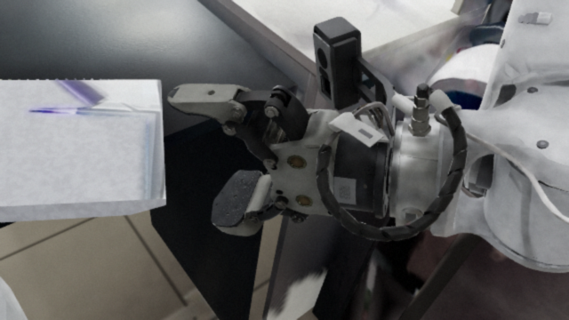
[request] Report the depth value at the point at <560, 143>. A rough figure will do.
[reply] approx. 0.22 m
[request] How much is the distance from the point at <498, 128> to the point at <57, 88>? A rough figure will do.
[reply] approx. 0.39 m
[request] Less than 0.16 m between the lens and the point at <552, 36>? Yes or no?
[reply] no
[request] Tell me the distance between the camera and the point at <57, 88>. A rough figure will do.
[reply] approx. 0.43 m
